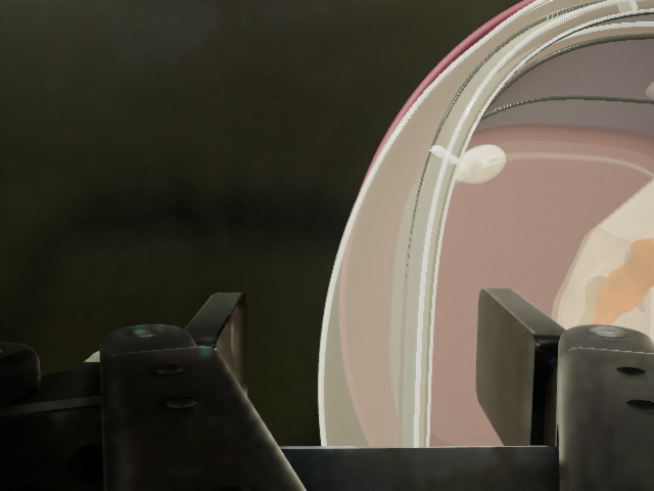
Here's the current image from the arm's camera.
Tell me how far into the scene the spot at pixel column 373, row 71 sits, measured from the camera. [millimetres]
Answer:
The spot at pixel column 373, row 71 sits about 210 millimetres away.
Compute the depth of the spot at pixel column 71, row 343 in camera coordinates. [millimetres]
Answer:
About 202 millimetres from the camera.
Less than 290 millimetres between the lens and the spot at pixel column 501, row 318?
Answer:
yes
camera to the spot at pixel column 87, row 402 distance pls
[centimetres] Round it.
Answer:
It's about 9 centimetres away.
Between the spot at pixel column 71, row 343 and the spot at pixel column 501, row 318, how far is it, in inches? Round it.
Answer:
approx 5 inches
